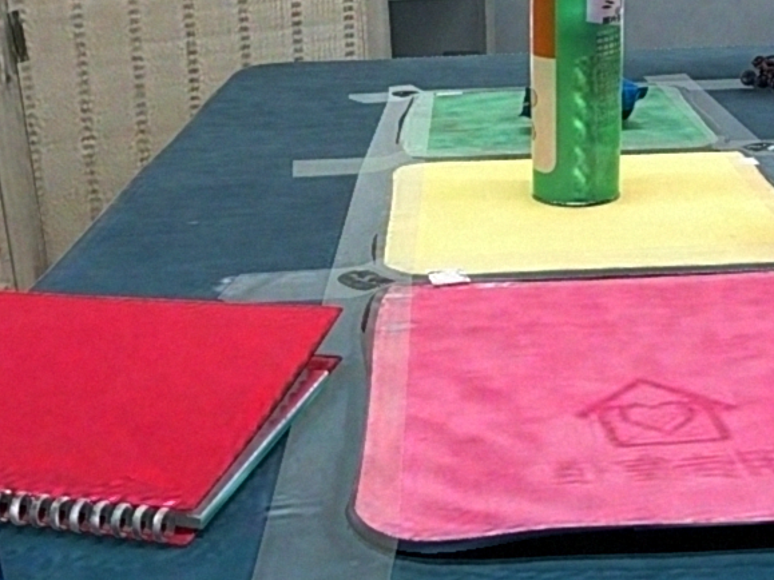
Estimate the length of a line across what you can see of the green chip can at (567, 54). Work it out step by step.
Actual span ≈ 6.5 cm
Endpoints: (530, 54), (622, 54)
Span in pixels = 622 - 530 = 92 px
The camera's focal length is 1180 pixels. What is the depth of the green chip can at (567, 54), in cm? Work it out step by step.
Distance = focal length · actual span / span in pixels = 1180 · 6.5 / 92 = 83.4 cm
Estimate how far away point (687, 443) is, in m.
0.518
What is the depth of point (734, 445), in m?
0.513
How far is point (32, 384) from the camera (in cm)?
56.9
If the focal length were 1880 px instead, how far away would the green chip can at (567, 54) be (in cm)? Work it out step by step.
Distance = focal length · actual span / span in pixels = 1880 · 6.5 / 92 = 132.8 cm
